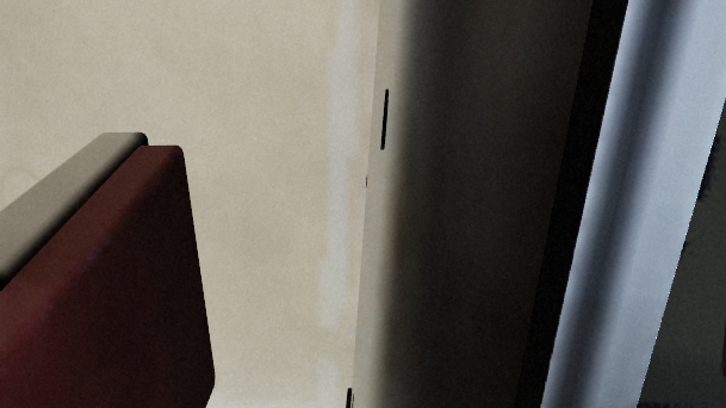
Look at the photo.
Pixel x=229, y=90 is to the right of the end effector, true? Yes or no?

No.

What move do the gripper fingers need, in their own frame, to reach pixel x=291, y=397? (in cm)

6.2 cm to the left; 17.2 cm down; 24.7 cm forward.

Estimate how much forward motion is left before the fingertips draw even with pixel x=229, y=90. (in cm)

~23.2 cm.

